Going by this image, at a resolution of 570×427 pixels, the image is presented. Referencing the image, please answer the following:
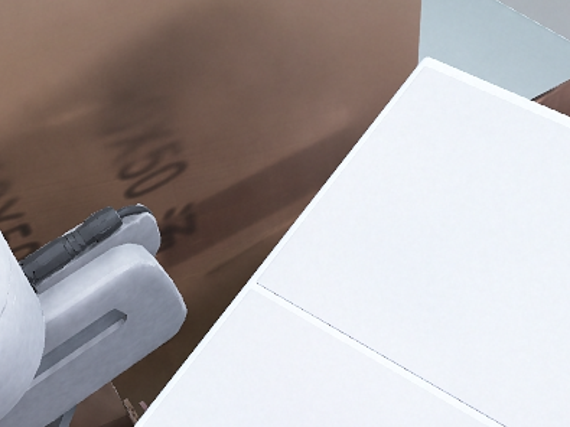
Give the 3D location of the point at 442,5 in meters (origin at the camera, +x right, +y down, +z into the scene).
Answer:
(0.159, -0.210, 0.996)

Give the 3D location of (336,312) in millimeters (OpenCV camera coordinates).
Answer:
(16, 31, 309)

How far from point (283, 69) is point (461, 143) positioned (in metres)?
0.223

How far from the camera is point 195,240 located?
2.042ft

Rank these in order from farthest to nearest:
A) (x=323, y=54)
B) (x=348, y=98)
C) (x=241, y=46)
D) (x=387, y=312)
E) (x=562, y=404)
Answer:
(x=348, y=98) → (x=323, y=54) → (x=241, y=46) → (x=387, y=312) → (x=562, y=404)

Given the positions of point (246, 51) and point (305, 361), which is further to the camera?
point (246, 51)

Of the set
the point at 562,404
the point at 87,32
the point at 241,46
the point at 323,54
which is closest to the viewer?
the point at 562,404

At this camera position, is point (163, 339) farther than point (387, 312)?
Yes

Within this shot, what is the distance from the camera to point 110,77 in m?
0.482

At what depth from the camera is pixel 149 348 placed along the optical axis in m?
0.456

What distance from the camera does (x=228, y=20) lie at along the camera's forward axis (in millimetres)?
499

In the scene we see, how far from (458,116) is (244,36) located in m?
0.192

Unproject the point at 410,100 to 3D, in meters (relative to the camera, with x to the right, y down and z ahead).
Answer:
(0.045, -0.041, 0.356)

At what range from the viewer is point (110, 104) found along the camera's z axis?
0.495 meters

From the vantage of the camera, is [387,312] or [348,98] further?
[348,98]

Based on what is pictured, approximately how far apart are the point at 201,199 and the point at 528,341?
0.325 m

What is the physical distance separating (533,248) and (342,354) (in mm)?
72

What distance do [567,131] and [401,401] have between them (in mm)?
118

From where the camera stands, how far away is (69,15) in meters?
0.440

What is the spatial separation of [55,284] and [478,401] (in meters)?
0.191

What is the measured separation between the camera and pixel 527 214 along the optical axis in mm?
325

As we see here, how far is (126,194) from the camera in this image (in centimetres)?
55.3

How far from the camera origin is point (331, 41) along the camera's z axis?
0.556m
